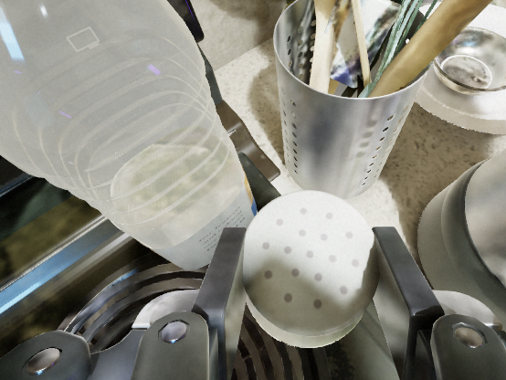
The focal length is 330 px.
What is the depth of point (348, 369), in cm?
25.3
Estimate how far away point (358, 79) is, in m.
0.306
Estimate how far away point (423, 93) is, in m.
0.400
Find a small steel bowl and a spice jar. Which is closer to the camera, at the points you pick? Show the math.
Small steel bowl: pixel (501, 57), depth ≈ 44.9 cm
Spice jar: pixel (322, 254), depth ≈ 9.5 cm
Depths: 9.5 < 44.9
Closer: spice jar
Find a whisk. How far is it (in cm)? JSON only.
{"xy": [405, 3], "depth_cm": 22.9}
